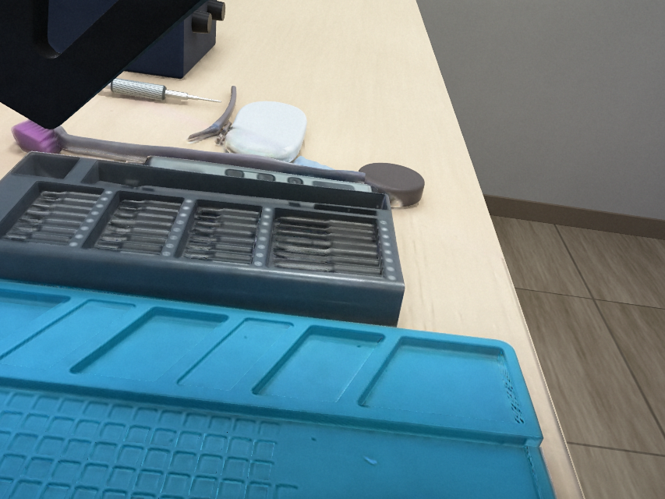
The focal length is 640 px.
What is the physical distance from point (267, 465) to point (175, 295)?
0.280 ft

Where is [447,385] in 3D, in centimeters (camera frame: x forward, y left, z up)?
(23.7, -4.3, -5.1)

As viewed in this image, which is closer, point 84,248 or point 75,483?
point 75,483

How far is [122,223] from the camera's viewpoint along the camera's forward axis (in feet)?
0.897

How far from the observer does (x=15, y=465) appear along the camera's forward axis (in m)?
0.186

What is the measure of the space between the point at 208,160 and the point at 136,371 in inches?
6.45

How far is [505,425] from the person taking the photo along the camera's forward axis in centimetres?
21.6

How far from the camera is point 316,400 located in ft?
0.706

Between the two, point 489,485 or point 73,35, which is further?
point 73,35

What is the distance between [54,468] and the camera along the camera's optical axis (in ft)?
0.608

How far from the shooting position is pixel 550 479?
20.4 cm

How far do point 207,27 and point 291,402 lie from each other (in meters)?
0.400

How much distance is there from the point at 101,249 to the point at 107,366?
0.189 ft

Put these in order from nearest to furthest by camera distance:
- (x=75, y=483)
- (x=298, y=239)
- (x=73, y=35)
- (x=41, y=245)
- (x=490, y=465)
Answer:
(x=75, y=483)
(x=490, y=465)
(x=41, y=245)
(x=298, y=239)
(x=73, y=35)

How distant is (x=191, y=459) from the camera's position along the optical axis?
7.70 inches

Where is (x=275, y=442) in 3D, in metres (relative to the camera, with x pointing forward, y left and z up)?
(0.204, 0.018, -0.062)

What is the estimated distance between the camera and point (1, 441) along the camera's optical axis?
19.2cm

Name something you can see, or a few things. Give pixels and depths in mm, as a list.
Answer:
- silver screwdriver [135, 86]: 462 mm
